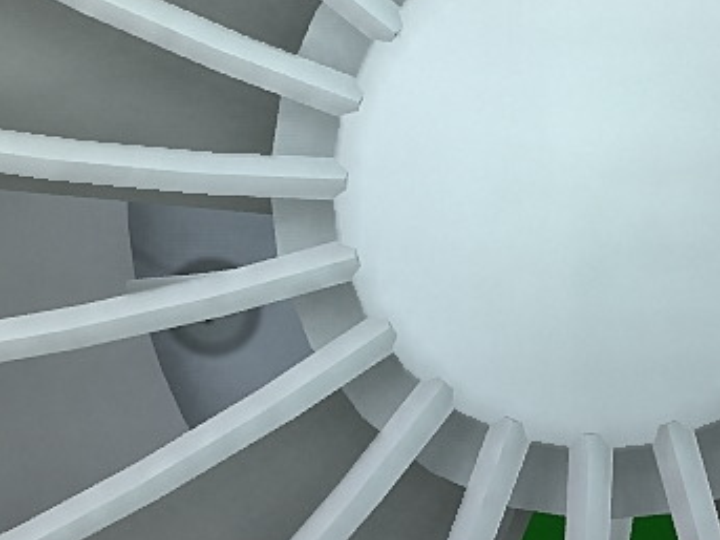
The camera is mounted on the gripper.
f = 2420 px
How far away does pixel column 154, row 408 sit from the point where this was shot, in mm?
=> 108
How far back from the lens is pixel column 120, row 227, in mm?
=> 110
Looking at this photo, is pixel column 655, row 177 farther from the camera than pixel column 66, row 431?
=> No
